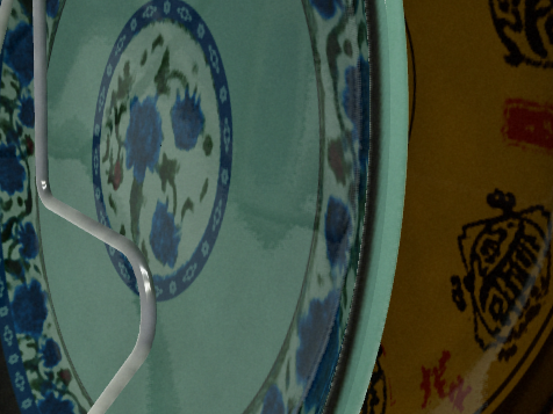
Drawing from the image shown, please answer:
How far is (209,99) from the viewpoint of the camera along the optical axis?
145 mm

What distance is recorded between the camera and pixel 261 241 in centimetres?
13.1

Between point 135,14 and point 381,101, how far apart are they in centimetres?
9.0

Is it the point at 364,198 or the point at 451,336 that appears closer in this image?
the point at 364,198

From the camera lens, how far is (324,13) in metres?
0.12

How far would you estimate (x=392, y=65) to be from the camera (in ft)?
0.29

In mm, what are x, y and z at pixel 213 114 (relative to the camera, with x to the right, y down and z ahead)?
(-10, -15, 144)

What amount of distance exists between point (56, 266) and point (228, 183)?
0.07 meters

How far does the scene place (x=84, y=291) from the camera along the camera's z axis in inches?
7.27

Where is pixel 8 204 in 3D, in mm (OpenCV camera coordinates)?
(-64, -1, 208)

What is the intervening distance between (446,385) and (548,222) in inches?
1.22

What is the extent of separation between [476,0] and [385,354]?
59 mm

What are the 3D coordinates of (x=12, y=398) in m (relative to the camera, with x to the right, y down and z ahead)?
(-0.058, 0.042, 0.191)

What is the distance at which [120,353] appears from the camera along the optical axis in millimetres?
170

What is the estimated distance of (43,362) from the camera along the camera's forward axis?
19.2cm

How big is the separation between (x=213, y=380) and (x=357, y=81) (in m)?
0.06

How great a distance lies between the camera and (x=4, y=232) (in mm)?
208

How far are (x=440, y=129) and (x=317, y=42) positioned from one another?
33 mm

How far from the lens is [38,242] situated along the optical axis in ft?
0.66
